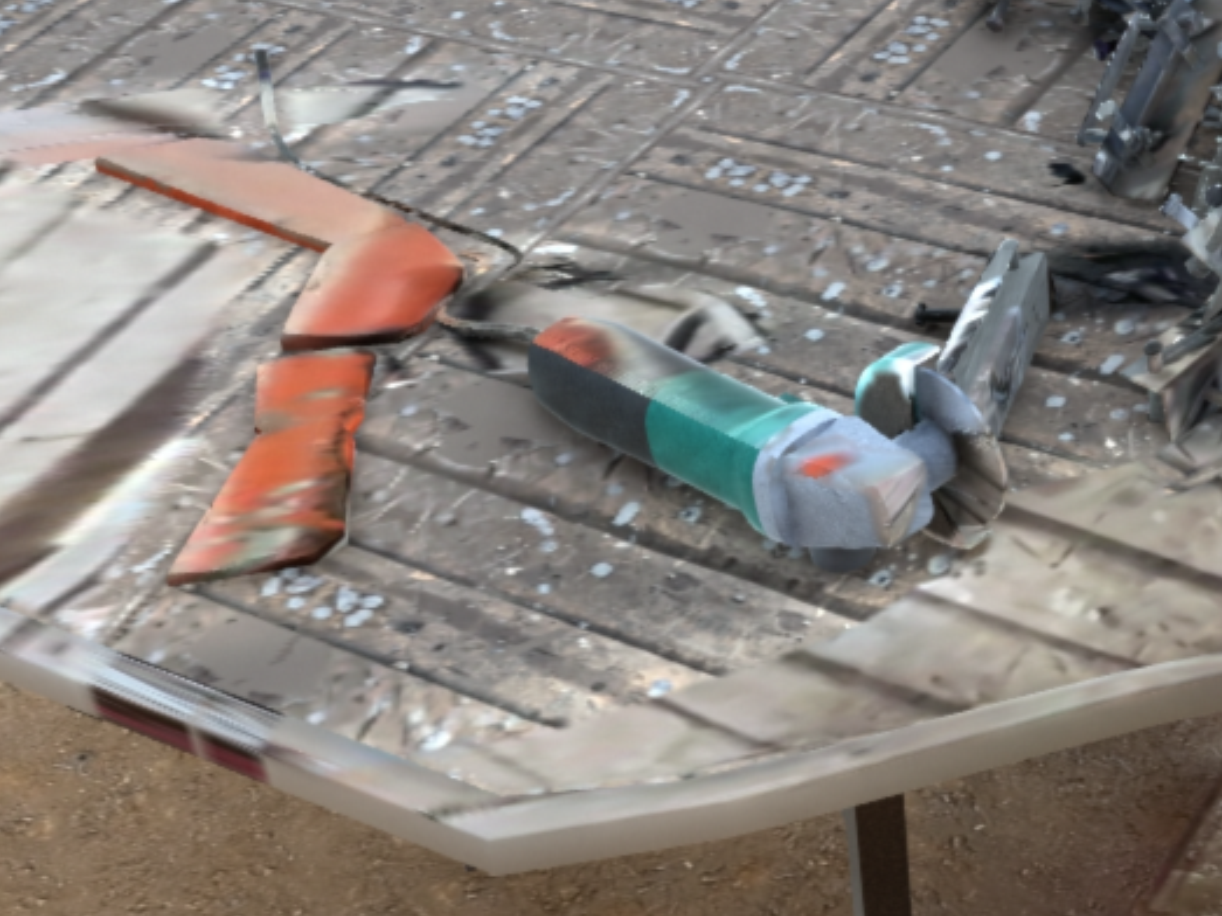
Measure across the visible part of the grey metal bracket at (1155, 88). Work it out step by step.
Real size: about 13.6 cm
Opposite edges: (1107, 190), (1193, 12)
Apparent size = sqrt((1193 - 1107)^2 + (190 - 12)^2) = 198 px
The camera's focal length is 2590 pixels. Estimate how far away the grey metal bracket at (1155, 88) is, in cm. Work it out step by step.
Distance from the camera = focal length * real size / apparent size = 2590 * 13.6 / 198 = 177.9 cm
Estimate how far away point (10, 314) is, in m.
1.78
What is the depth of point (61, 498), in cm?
160.1
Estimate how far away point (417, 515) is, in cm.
154.9
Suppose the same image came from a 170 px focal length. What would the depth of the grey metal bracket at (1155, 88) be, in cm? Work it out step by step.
Distance from the camera = focal length * real size / apparent size = 170 * 13.6 / 198 = 11.7 cm
